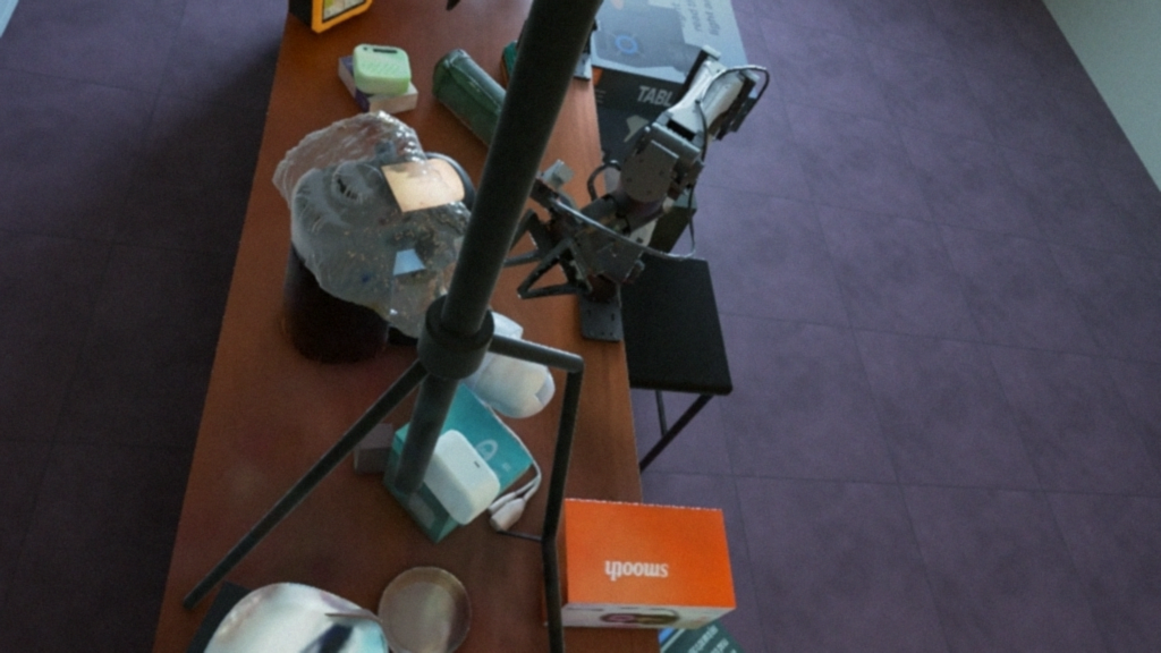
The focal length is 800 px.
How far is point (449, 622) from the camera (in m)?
0.972
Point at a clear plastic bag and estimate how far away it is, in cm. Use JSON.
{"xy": [397, 265], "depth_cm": 93.2}
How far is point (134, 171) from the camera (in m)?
2.346
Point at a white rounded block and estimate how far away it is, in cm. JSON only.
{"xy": [460, 483], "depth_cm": 81.0}
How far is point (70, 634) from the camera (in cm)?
169.3
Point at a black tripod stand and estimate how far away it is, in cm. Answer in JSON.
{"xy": [452, 344], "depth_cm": 59.0}
